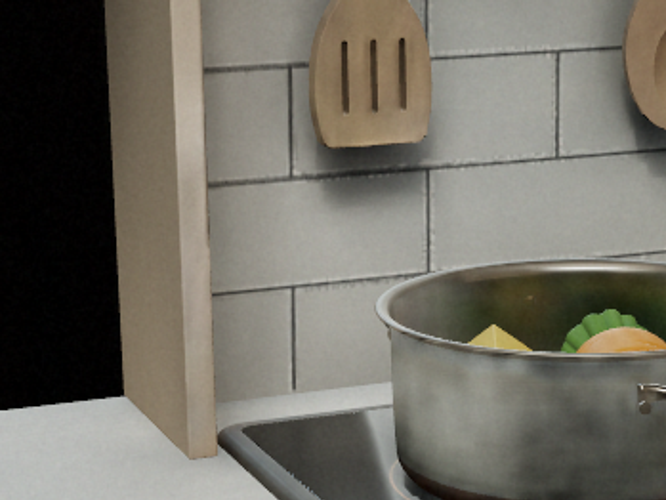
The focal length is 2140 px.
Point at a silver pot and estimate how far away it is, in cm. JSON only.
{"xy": [458, 449], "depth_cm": 59.0}
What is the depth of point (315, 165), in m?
0.72
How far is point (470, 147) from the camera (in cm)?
74.3
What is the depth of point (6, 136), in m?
1.45
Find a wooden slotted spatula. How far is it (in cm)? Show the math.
Position in the image: (352, 75)
Edge pixels: (309, 74), (430, 74)
Size in pixels = 430 − 309 = 121 px
Actual size ≈ 4.1 cm
Depth = focal length × actual size / size in pixels = 2140 × 4.1 / 121 = 72.5 cm
